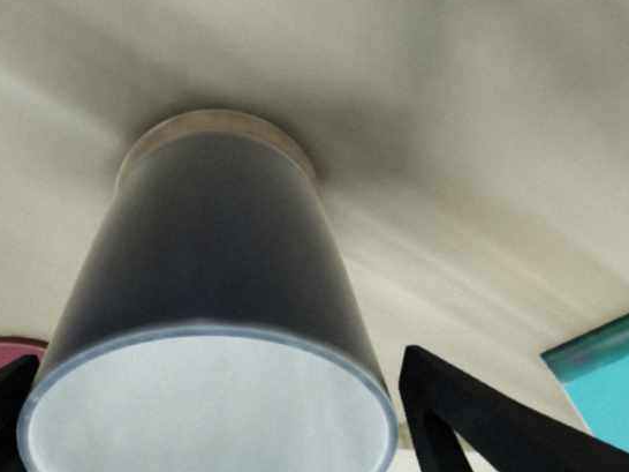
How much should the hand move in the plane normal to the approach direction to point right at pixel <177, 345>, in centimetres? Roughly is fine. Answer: 2 cm left / 3 cm down
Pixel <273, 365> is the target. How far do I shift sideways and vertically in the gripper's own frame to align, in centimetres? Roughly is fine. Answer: 2 cm right / 3 cm down
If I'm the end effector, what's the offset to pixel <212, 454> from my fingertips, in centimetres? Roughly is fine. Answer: 0 cm left / 4 cm down / 1 cm forward
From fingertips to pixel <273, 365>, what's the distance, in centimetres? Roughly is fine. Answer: around 5 cm
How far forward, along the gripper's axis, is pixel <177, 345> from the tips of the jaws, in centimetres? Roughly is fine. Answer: around 5 cm
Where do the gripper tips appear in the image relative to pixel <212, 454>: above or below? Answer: above
